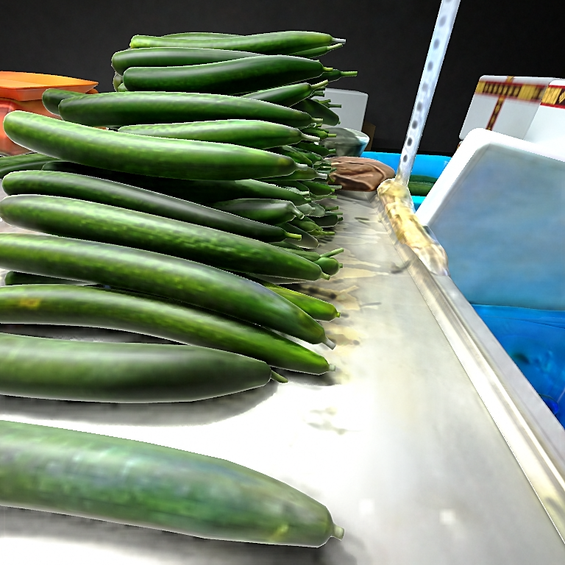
The direct distance between the cucumber located at (104, 382) and the spot at pixel (504, 140) works out to 46 cm.
The distance between the lens and the cucumber located at (104, 382) is 19 cm.
The spot at pixel (87, 384) lies at a distance from the spot at pixel (33, 507) of about 6 cm.
